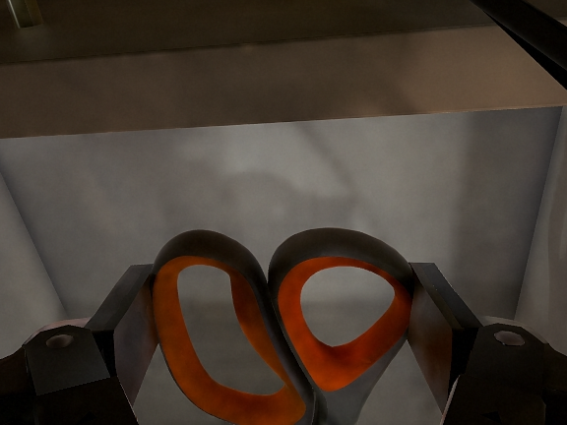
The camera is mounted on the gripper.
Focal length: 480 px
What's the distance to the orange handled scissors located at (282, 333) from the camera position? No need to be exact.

approximately 14 cm

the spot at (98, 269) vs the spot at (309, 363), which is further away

the spot at (98, 269)

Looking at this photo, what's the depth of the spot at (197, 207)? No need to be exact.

approximately 24 cm

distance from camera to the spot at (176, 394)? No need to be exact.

approximately 33 cm

